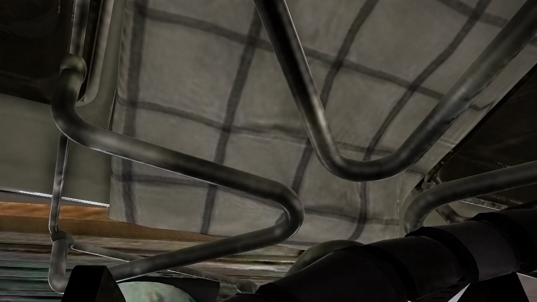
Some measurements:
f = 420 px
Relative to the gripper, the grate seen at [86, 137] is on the left.
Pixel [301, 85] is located 41 millimetres from the end effector's fingertips.
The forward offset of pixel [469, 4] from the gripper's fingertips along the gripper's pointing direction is 82 millimetres.
